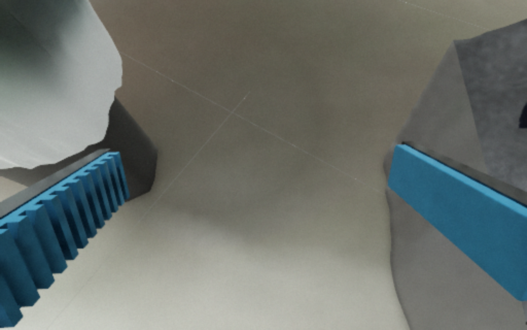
How far is it from the fingertips to pixel (65, 66) in cm? Format: JSON
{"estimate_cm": 39.2}
Advance the TCP 60 centimeters along its approach direction: would it remain short of pixel (51, 57)? Format: JSON
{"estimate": false}
Should you shift left or right to be lined up with pixel (51, 57)? Format: JSON
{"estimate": "left"}
The gripper should point straight at pixel (53, 56). How far must it move in each in-plane direction in cm? Format: JSON Count left and down as positive.
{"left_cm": 24.9, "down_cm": -4.2}
